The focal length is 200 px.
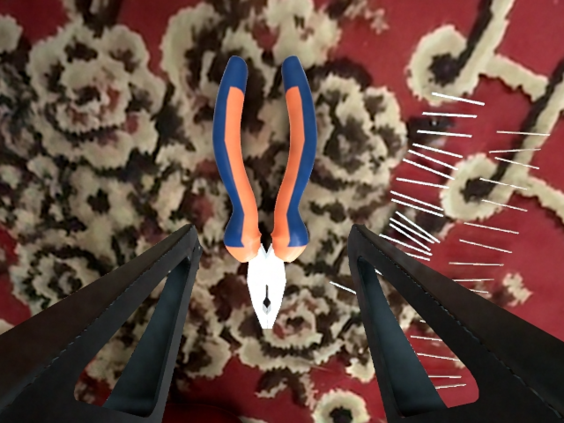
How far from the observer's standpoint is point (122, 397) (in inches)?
2.31

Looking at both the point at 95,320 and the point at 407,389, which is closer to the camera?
the point at 95,320

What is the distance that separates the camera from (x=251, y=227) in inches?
4.34

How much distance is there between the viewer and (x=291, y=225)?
110 millimetres

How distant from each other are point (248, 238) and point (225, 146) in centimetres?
5.2

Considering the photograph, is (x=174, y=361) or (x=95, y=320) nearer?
(x=95, y=320)

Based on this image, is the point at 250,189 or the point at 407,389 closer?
the point at 407,389

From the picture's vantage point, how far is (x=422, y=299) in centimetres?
5.1

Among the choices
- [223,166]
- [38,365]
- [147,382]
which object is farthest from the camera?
[223,166]

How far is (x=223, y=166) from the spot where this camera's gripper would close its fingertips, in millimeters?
47

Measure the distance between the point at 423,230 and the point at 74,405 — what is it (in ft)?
0.548

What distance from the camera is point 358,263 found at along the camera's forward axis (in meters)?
0.084

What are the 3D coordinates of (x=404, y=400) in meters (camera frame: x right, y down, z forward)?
(0.038, 0.059, 0.065)

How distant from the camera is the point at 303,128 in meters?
0.104

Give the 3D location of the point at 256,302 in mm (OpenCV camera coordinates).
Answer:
(-18, 56, 121)

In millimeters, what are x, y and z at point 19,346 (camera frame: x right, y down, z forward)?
(-46, 23, 31)

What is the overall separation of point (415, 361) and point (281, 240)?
71mm

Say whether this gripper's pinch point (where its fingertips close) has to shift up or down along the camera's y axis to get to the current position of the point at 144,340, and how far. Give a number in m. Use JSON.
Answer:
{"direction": "down", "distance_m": 0.035}

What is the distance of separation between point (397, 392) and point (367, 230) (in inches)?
2.10

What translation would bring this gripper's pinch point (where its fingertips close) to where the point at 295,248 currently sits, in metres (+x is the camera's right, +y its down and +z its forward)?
(0.011, 0.011, 0.022)

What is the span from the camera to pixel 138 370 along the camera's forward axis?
6.2 centimetres

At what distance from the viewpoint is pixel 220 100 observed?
0.325 ft

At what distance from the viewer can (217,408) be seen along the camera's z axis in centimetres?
14.4

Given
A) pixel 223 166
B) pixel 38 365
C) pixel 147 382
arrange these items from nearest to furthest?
pixel 38 365 → pixel 147 382 → pixel 223 166

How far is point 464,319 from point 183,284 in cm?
8.4

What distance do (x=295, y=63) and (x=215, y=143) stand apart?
5.8 centimetres

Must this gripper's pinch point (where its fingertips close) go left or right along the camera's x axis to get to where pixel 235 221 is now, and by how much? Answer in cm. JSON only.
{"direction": "left", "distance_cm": 2.2}
